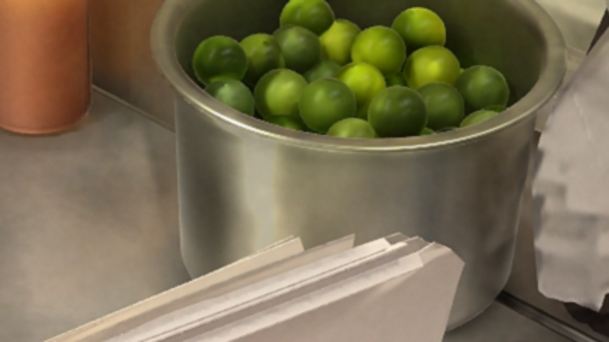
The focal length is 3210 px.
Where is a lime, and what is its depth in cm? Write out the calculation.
Location: (271, 87)
Endpoints: (281, 69), (281, 114)
Apparent size = 114 − 69 = 45 px
True size ≈ 2.1 cm
Distance from the camera = focal length × true size / apparent size = 3210 × 2.1 / 45 = 149.8 cm
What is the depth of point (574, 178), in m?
1.394
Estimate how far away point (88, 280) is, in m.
1.448
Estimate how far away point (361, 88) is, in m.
1.434
